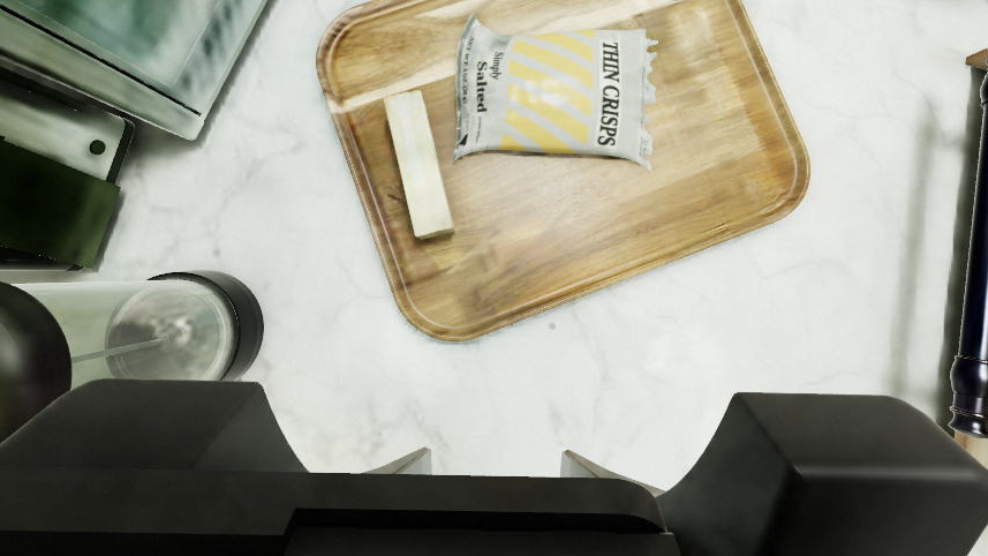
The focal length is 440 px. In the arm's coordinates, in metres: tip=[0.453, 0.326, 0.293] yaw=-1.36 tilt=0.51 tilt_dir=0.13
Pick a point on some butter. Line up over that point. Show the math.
Butter: at (420, 136)
Where the gripper would land: (487, 342)
Offset right in the picture ≈ -0.059 m
Offset up in the picture ≈ 0.170 m
Picture right, in the arm's axes = (cos(yaw), sin(yaw)) = (cos(-1.36), sin(-1.36)) = (0.209, -0.978)
Picture up, in the arm's axes = (-sin(yaw), cos(yaw)) = (0.978, 0.209)
Move = offset right × picture right + offset up × picture up = -0.059 × (0.209, -0.978) + 0.170 × (0.978, 0.209) = (0.154, 0.093) m
Goal = tip + move = (0.453, 0.326) + (0.154, 0.093) = (0.607, 0.419) m
Distance to move = √(0.154² + 0.093²) = 0.180 m
Lined up before the move (within 0.02 m)? 0.180 ≥ 0.02, so no
